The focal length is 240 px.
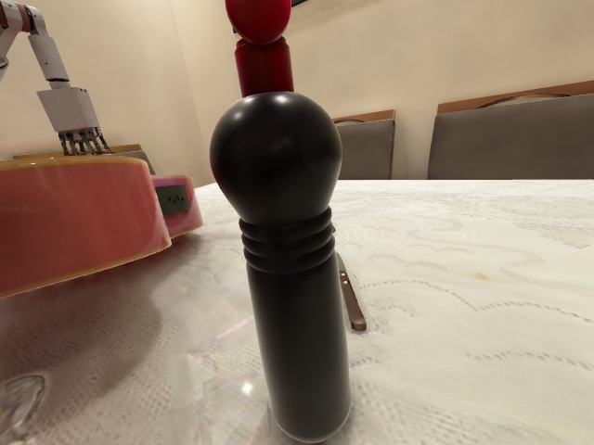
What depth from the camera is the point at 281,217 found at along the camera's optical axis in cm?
11.3

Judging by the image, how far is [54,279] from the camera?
202mm

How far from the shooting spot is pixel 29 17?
18.47 inches

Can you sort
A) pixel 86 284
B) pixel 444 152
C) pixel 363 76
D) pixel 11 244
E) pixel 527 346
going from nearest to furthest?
pixel 11 244 < pixel 527 346 < pixel 86 284 < pixel 444 152 < pixel 363 76

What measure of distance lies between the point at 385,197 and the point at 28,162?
0.704m

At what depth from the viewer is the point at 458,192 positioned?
2.205ft

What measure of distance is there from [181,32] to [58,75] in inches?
47.56

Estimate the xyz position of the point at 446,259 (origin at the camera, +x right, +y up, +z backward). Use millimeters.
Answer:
(229, -56, -369)

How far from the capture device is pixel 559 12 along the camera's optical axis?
69.6cm

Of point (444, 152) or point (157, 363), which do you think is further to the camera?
point (444, 152)

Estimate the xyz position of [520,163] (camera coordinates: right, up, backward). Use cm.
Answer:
(67.7, 17.9, -73.1)

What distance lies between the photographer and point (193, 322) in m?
0.303

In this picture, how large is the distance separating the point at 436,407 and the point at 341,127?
1022 mm

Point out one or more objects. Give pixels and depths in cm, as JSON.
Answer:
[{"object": "black bottle", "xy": [290, 150], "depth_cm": 9.7}, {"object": "pink guitar", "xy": [125, 220], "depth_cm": 23.3}]

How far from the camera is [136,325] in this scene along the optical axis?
0.309 metres

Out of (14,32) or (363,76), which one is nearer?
(14,32)

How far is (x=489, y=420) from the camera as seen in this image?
0.172 m

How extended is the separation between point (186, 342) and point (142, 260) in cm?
29.9
